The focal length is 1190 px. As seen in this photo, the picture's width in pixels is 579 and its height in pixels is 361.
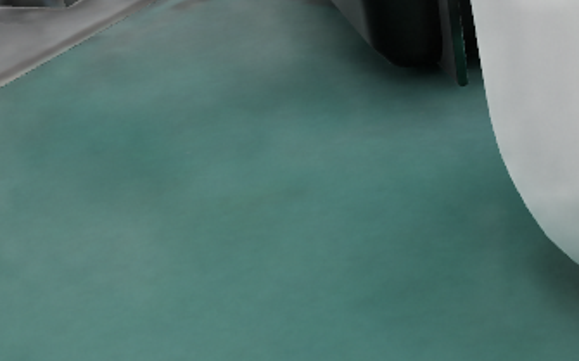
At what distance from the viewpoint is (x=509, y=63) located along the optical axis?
0.853 ft

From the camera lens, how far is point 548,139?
25.8 centimetres

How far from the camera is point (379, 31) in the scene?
1.392ft

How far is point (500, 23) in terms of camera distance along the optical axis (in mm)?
257

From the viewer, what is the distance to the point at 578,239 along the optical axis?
27.2cm

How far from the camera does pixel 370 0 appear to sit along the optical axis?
0.420 metres

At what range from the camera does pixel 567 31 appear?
0.241 m
